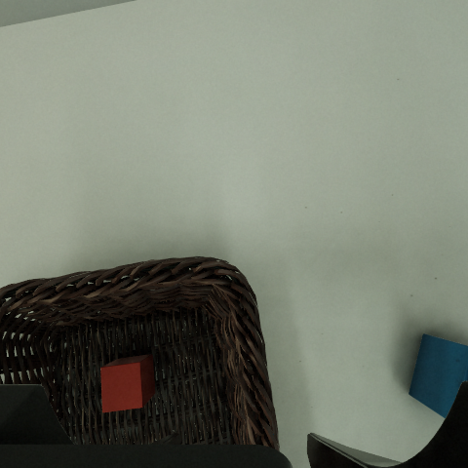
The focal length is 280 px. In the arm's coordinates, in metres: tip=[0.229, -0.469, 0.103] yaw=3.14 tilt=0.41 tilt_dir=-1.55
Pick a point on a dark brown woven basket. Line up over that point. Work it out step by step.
Dark brown woven basket: at (166, 298)
Where the gripper would land: (242, 392)
Gap right in the image ≈ -0.056 m
Gap up in the image ≈ 0.064 m
Image right, in the arm's axes = (cos(yaw), sin(yaw)) = (cos(3.14), sin(3.14)) = (-1.000, 0.002)
Image up, in the arm's axes = (-sin(yaw), cos(yaw)) = (-0.002, -1.000)
Move = gap right × image right + gap up × image up = -0.056 × (-1.000, 0.002) + 0.064 × (-0.002, -1.000) = (0.056, -0.064) m
New position = tip + move = (0.229, -0.469) + (0.056, -0.064) = (0.285, -0.533) m
Length of the move = √(0.056² + (-0.064)²) = 0.085 m
Lined up before moving (within 0.02 m)? 0.085 ≥ 0.02, so no
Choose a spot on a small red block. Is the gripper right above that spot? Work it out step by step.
Small red block: at (117, 385)
Where the gripper would land: (242, 392)
Gap right in the image ≈ -0.086 m
Gap up in the image ≈ 0.007 m
Image right, in the arm's axes = (cos(yaw), sin(yaw)) = (cos(3.14), sin(3.14)) = (-1.000, 0.002)
Image up, in the arm's axes = (-sin(yaw), cos(yaw)) = (-0.002, -1.000)
Move = gap right × image right + gap up × image up = -0.086 × (-1.000, 0.002) + 0.007 × (-0.002, -1.000) = (0.086, -0.007) m
New position = tip + move = (0.229, -0.469) + (0.086, -0.007) = (0.315, -0.476) m
Length of the move = √(0.086² + (-0.007)²) = 0.086 m
Lined up (within 0.02 m)? 0.086 ≥ 0.02, so no
